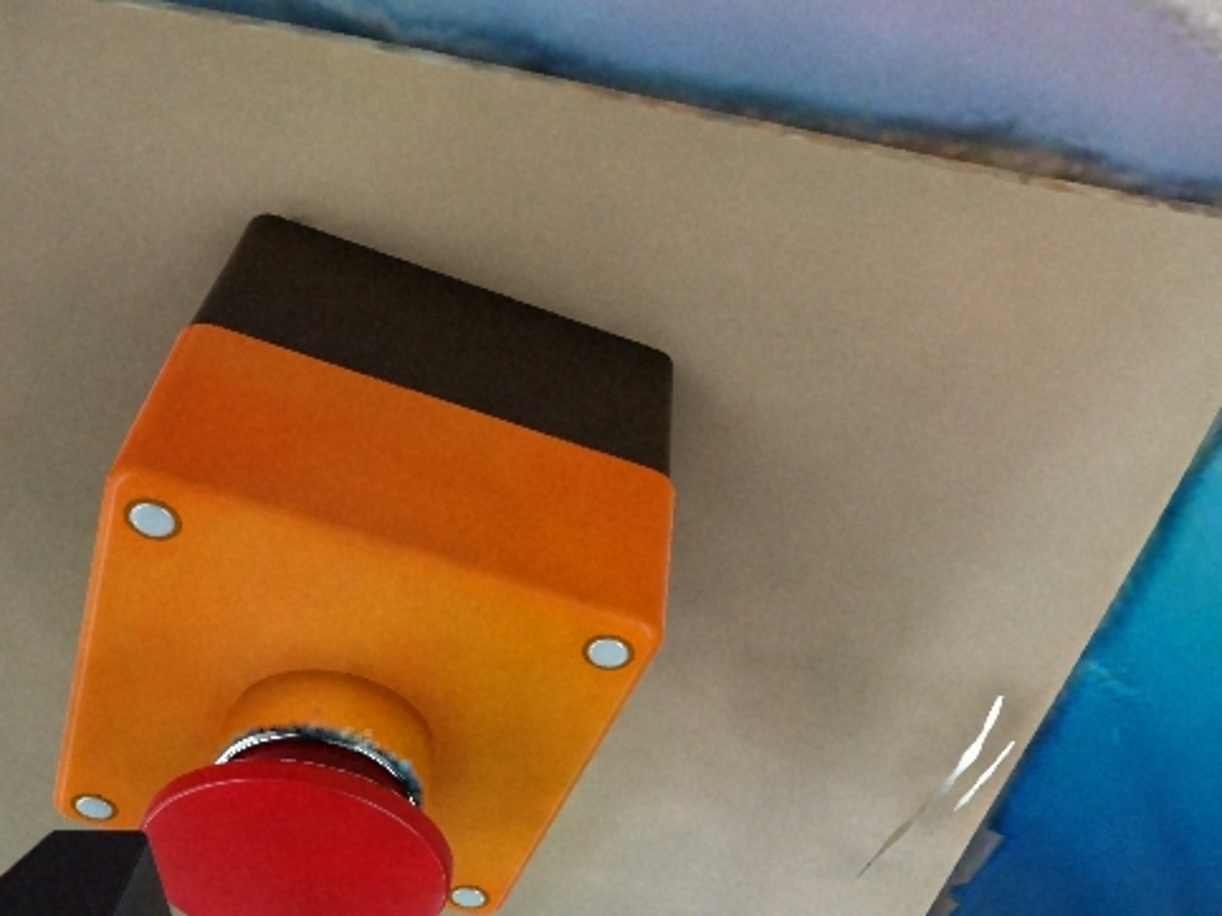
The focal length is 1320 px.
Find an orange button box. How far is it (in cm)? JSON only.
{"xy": [474, 606], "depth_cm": 16.7}
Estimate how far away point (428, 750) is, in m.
0.180
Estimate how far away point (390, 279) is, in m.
0.199
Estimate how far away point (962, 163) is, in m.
0.194
